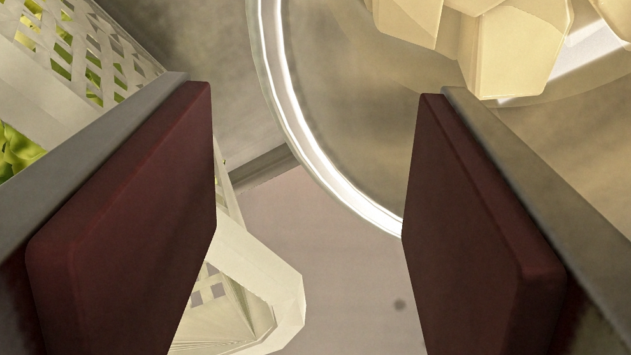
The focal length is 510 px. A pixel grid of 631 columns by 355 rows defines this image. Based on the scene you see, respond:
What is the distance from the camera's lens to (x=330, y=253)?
490mm

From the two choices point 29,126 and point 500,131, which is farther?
point 29,126

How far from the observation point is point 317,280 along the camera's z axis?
18.61 inches

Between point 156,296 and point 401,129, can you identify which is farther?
point 401,129

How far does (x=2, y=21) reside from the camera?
0.140 metres

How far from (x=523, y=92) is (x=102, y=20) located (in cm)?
16.5

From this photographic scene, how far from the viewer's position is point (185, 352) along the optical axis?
21.7 centimetres

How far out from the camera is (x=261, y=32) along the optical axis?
0.102 m

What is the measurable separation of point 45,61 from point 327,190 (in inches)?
3.51

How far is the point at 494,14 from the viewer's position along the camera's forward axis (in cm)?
17.3

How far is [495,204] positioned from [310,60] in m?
0.097

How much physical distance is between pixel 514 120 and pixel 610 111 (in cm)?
3.4

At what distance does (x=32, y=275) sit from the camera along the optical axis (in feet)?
0.108

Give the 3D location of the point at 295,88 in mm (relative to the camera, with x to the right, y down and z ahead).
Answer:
(-4, -20, 113)

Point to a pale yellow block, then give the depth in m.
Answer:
[496, 64], 0.183 m

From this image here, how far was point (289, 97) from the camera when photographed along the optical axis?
0.114m

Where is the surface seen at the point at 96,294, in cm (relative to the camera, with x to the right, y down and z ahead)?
(-1.6, 0.8, 3.6)

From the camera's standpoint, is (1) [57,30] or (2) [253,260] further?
(1) [57,30]
